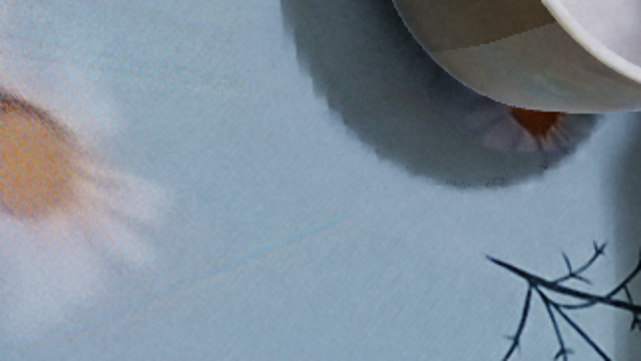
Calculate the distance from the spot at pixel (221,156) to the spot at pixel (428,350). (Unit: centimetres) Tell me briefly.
distance from the spot at pixel (221,156) to the spot at pixel (428,350) is roughly 7.0 cm
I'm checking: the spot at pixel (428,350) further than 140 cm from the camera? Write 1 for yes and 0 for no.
0
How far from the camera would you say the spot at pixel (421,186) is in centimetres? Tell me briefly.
Looking through the camera, the spot at pixel (421,186) is about 61.5 cm away.
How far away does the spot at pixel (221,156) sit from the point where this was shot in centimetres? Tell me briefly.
From the lens, the spot at pixel (221,156) is about 58.8 cm away.
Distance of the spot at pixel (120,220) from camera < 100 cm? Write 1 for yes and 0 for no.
1
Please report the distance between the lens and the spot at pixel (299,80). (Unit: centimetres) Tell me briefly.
The spot at pixel (299,80) is at a depth of 60.2 cm.
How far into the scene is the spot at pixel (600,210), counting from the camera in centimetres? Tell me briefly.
From the lens, the spot at pixel (600,210) is about 64.3 cm away.
